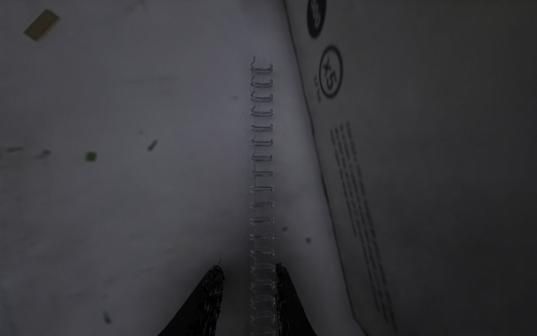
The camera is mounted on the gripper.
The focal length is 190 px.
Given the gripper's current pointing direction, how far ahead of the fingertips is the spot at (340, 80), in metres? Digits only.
0.020

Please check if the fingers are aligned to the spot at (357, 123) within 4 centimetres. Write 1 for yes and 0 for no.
0

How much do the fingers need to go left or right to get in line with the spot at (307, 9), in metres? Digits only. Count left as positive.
-0.028

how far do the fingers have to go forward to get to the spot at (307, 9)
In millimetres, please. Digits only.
50

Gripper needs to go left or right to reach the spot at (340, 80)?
right

